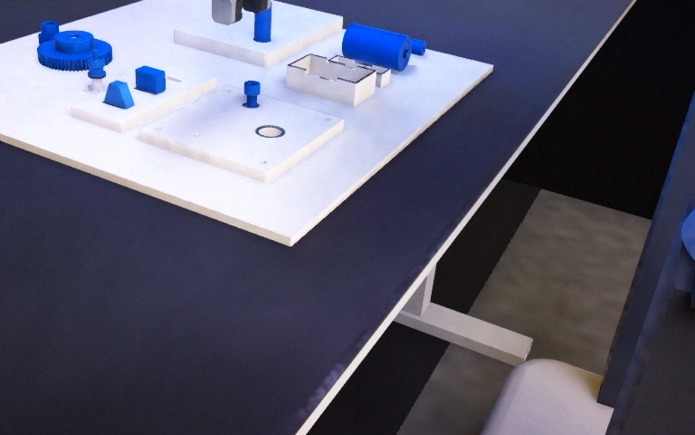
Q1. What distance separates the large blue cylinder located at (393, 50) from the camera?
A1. 710 mm

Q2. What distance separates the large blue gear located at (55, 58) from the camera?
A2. 658 mm

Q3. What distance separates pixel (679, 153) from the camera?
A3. 928 mm

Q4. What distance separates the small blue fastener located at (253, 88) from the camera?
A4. 597 mm

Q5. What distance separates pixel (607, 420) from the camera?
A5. 1103 mm

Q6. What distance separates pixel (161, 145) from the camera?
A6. 552 mm

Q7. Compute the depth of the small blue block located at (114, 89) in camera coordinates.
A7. 582 mm

